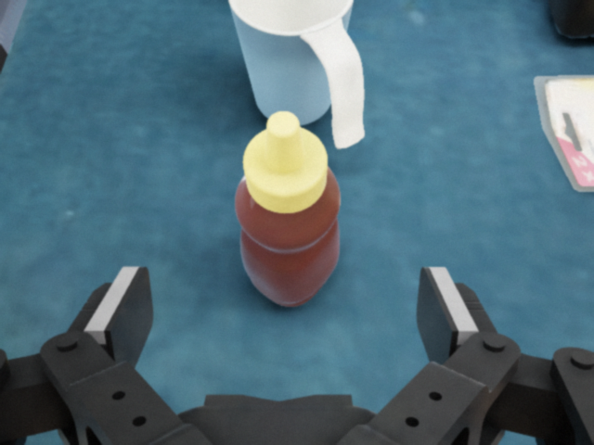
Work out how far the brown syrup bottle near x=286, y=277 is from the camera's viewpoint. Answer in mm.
313 millimeters
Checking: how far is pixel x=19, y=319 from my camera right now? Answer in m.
0.364 meters
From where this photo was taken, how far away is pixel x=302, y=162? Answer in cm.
25.2 centimeters
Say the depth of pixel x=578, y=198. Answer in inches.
15.7 inches
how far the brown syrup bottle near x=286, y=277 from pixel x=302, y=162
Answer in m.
0.085 meters
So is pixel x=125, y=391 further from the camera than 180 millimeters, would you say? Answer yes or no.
no
